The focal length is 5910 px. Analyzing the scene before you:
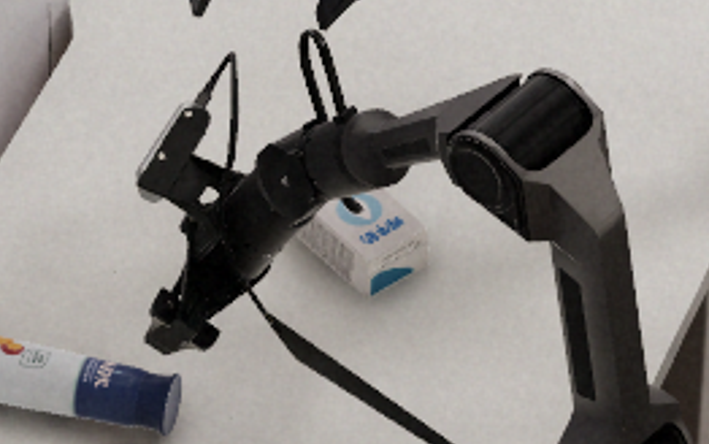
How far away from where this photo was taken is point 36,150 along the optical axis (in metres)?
4.761

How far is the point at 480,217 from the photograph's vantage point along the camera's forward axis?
4.704 metres

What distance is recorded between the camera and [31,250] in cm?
467.6

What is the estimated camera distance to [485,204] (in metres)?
4.090

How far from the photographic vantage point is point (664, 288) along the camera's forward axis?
4646 mm

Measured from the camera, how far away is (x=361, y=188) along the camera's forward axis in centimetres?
423.4

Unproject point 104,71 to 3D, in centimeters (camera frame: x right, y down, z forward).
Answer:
(-20.4, -12.3, 482.9)

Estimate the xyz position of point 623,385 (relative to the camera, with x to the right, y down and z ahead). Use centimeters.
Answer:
(18.9, 11.5, 416.9)

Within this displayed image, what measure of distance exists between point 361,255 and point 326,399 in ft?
0.418

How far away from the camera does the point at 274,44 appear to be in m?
4.853

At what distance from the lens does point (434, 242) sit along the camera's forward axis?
15.365 ft

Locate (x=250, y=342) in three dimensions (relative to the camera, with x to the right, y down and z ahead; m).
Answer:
(-0.081, 0.094, 4.601)

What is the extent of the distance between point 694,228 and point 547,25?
10.47 inches

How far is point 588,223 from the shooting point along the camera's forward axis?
4.076 meters

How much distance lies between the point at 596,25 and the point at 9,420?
0.651 m

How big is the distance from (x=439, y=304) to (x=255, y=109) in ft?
0.884
